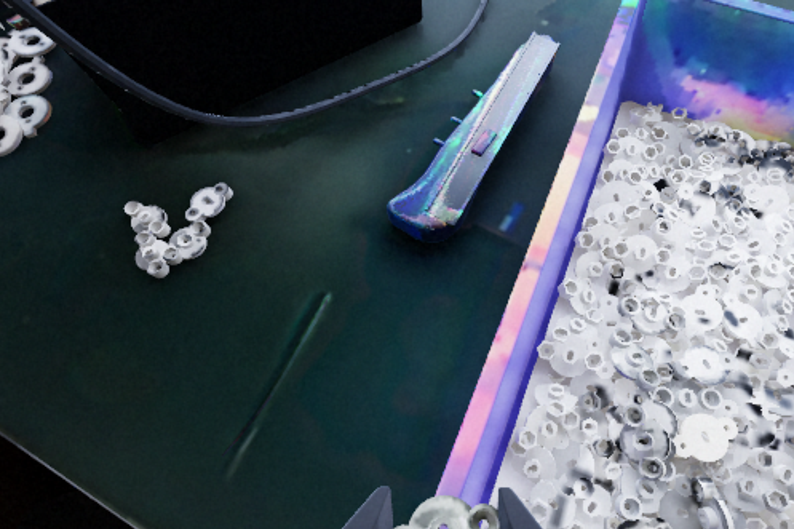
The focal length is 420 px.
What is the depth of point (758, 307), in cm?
20.1
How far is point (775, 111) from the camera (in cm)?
23.1
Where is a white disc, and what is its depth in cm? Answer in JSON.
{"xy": [694, 437], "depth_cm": 16.9}
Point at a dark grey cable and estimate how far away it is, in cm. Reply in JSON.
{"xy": [56, 32], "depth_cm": 12.9}
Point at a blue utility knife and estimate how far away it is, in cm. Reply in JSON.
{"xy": [425, 219], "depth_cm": 22.0}
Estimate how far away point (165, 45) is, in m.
0.214
